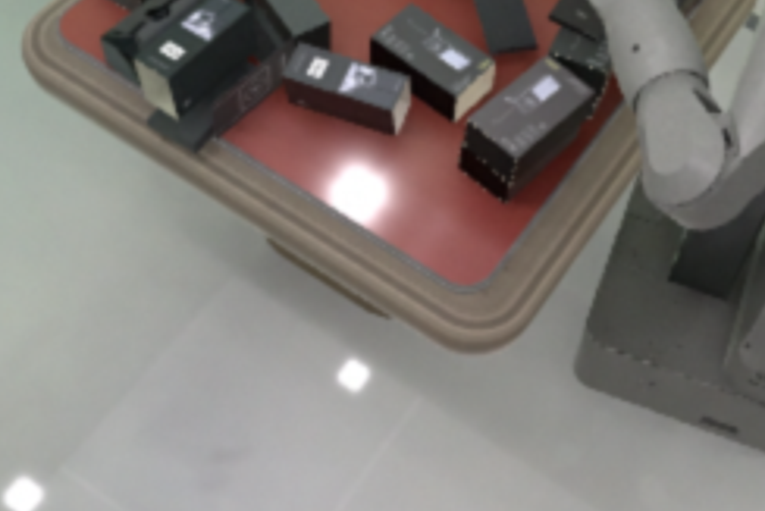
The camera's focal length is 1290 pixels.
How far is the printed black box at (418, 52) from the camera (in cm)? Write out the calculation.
Physical size ≈ 19.3 cm
Edges: (382, 27), (480, 96)
Size in the image = √((480 − 382)² + (96 − 27)²) = 120 px
Distance from the camera = focal length × physical size ÷ size in the image = 1290 × 19.3 ÷ 120 = 207.5 cm
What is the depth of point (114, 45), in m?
2.019
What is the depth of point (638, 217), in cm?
263.9
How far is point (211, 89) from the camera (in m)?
1.990
